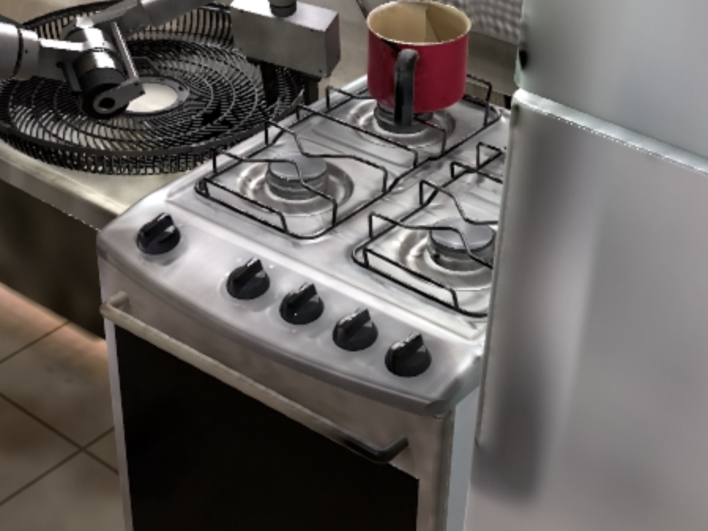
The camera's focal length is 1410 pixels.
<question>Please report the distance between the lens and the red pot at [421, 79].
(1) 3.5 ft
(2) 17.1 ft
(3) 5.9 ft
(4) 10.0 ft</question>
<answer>3</answer>
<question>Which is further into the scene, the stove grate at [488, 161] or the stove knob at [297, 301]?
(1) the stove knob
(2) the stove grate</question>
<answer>2</answer>
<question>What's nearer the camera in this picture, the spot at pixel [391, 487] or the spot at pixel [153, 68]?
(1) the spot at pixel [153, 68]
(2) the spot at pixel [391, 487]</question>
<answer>2</answer>
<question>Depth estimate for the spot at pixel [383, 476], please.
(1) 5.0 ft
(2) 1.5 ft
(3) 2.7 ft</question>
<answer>1</answer>
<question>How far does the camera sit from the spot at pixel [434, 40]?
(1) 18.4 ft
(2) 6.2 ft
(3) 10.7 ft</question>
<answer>2</answer>
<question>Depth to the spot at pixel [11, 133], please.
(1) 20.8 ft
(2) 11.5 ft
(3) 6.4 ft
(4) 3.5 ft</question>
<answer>3</answer>
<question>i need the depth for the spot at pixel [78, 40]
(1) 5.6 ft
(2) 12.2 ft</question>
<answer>1</answer>
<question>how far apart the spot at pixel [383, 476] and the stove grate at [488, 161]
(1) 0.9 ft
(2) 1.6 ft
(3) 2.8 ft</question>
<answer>2</answer>
